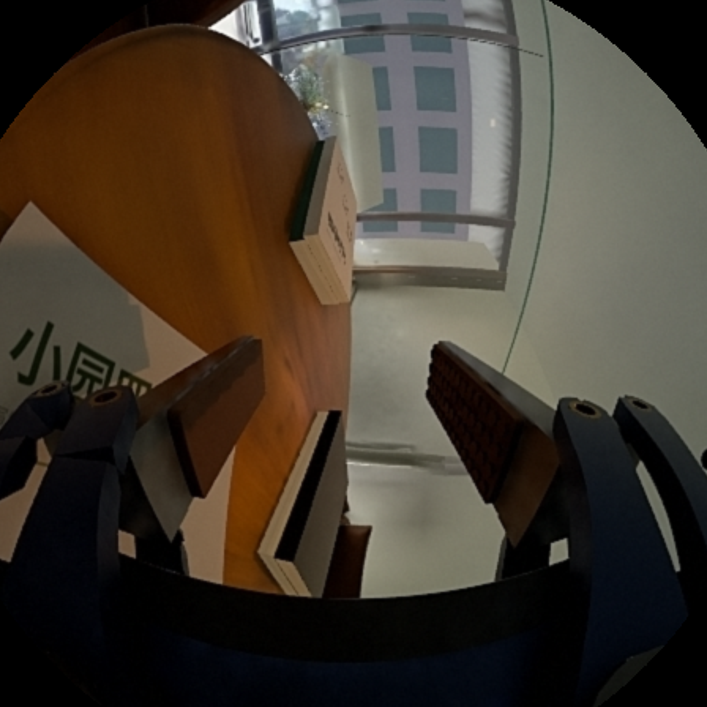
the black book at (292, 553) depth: 21.1 centimetres
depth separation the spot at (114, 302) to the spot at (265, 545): 14.4 centimetres
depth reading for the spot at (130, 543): 6.8 centimetres
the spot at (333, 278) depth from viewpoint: 35.2 centimetres
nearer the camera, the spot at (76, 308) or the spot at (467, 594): The spot at (467, 594)
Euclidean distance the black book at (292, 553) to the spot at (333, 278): 30.8 centimetres
